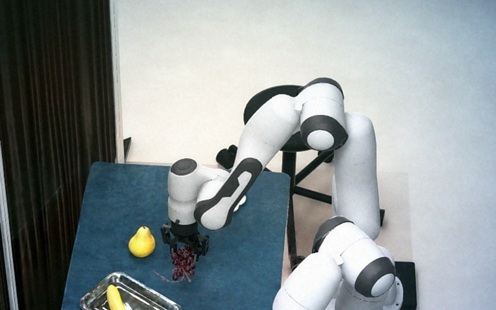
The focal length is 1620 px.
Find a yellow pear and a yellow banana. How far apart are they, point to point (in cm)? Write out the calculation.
Yellow pear: at (139, 245), depth ≈ 458.0 cm
Yellow banana: at (113, 293), depth ≈ 446.1 cm
Difference across the image ≈ 14.2 cm
Depth difference = 458.0 − 446.1 = 11.9 cm
Distance = √(difference across the image² + depth difference²) = √(14.2² + 11.9²) = 18.5 cm
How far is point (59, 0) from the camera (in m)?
4.493
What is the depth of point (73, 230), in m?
5.059
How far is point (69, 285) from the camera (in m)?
4.528
